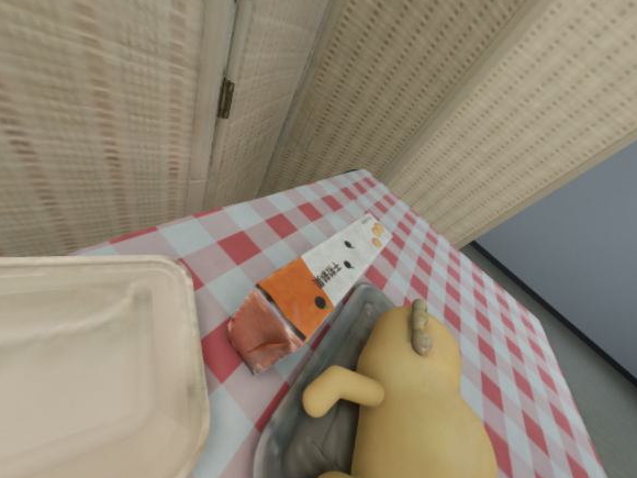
Quick one: depth of the yellow plush toy at x=410, y=393?
=> 160 mm
hey which is further back, the orange food box at x=291, y=302 or the point at x=339, y=438
=> the point at x=339, y=438
From this vantage point, how far off is the point at x=149, y=320?
=> 169 mm
Please estimate how far the yellow plush toy at x=410, y=393 lies from the point at x=86, y=477.
=> 199 mm
Checking: how far is the point at x=461, y=471 from my camera right now?
=> 126 mm
Would you say the point at x=241, y=133 or the point at x=488, y=120 is farther from the camera?
=> the point at x=488, y=120
Compute the depth of the point at x=26, y=321 in camera coordinates.
=> 136 mm
